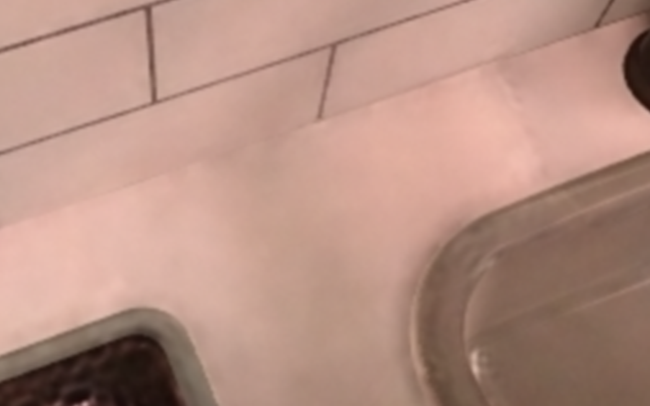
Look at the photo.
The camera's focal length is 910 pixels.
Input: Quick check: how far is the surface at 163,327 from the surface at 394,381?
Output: 6.1 cm.
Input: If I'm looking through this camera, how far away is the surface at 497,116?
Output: 28.1 cm.
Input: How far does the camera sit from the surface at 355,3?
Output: 22.8 cm.
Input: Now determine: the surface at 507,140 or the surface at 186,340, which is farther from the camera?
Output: The surface at 507,140.
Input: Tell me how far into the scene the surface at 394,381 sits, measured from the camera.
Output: 23.7 cm.
